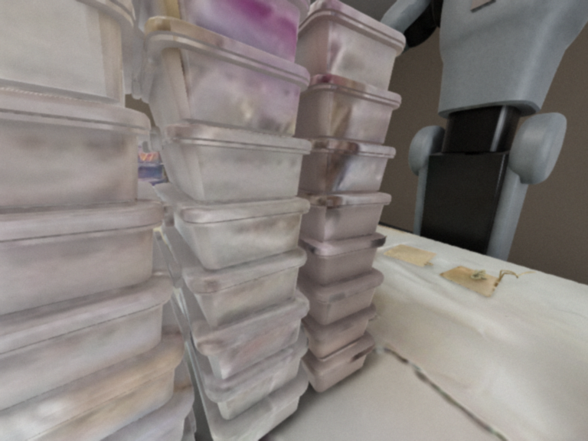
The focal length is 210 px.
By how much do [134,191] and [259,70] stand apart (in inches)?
2.70

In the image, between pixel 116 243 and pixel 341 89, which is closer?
pixel 116 243

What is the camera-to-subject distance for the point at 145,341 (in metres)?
0.088

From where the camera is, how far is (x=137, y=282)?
0.082 metres

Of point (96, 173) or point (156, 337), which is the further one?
point (156, 337)

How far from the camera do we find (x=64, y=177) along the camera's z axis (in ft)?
0.208

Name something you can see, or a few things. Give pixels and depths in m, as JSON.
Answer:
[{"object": "lidded box", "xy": [328, 341], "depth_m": 0.160}]

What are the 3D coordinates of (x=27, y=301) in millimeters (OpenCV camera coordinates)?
(-82, 25, 65)

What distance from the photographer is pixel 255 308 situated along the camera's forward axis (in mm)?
118

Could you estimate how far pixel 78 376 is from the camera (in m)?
0.077

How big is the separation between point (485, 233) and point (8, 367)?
71.1 centimetres

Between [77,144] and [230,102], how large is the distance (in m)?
0.052

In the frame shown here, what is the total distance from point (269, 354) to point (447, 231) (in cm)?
62.9

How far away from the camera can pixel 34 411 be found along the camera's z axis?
6.9 cm

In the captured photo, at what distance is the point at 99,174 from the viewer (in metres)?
0.068

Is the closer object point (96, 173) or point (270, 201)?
point (96, 173)

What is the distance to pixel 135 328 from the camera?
8.3 centimetres

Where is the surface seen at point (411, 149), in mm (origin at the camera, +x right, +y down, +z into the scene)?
(331, -199, 598)
